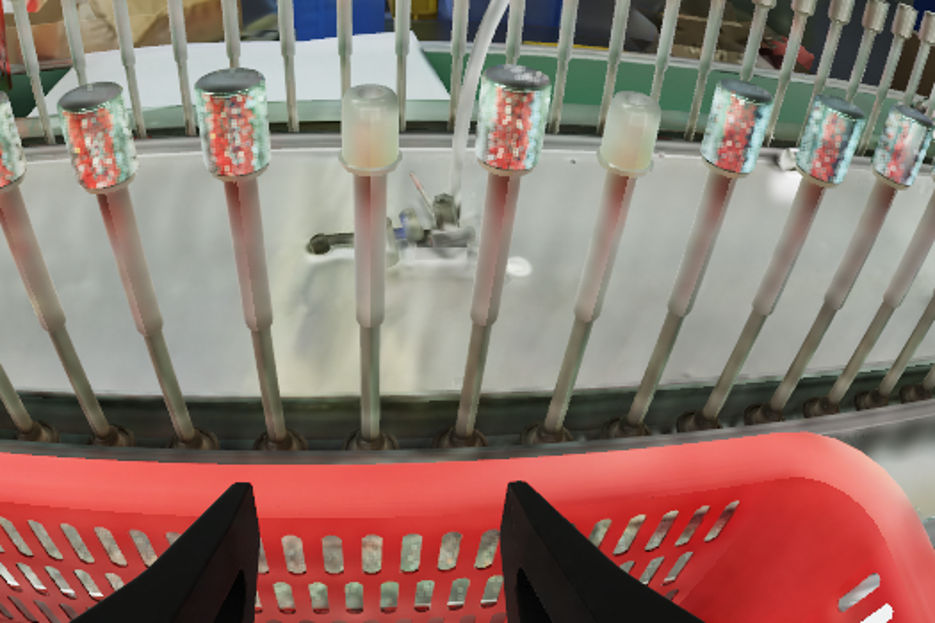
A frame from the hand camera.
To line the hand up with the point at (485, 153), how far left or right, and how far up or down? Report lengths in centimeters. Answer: Correction is 4.1 centimeters right and 2.1 centimeters up.
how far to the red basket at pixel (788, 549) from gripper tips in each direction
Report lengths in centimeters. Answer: Estimate: 17.3 centimeters right, 11.7 centimeters down and 7.3 centimeters forward.
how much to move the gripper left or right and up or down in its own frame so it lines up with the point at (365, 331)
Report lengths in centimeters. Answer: To center the point at (365, 331) on the tool axis, the gripper moves 0.4 centimeters left and 6.8 centimeters down.
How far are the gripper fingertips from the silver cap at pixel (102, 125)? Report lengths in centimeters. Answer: 17.1 centimeters.
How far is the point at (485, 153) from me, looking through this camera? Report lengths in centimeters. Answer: 24.0 centimeters or so.
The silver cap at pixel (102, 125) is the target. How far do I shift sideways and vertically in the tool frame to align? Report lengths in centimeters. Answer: In the gripper's own frame, pointing the fingers straight at the silver cap at pixel (102, 125) calls for a shift of 9.6 centimeters left and 3.8 centimeters up.
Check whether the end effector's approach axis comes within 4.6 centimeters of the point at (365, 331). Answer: No
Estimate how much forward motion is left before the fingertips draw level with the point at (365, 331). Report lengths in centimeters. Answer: About 17.8 centimeters along the axis.
